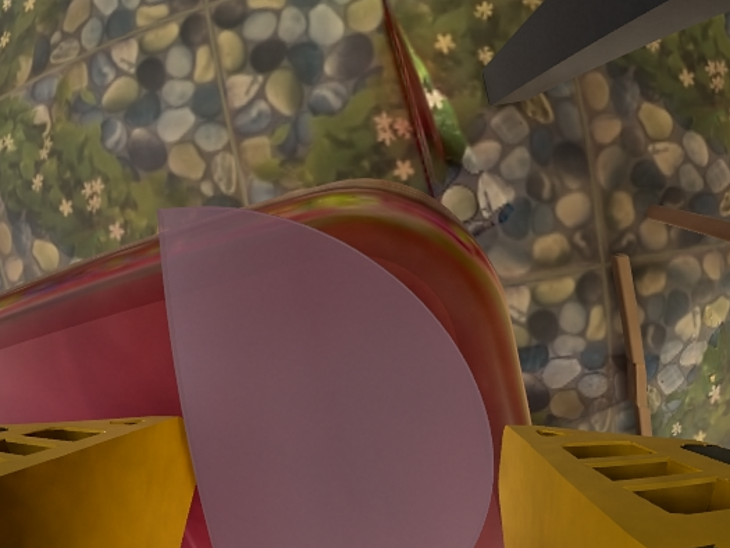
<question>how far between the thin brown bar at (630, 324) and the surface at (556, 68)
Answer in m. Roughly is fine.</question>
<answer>0.38</answer>
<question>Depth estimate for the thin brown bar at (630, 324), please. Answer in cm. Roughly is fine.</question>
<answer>57</answer>
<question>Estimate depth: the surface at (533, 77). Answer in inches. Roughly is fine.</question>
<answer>14</answer>
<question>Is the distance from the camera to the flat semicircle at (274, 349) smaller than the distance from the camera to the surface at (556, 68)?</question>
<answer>Yes</answer>
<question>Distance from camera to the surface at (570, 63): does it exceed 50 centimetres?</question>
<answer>No</answer>
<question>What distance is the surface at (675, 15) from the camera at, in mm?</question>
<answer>173</answer>
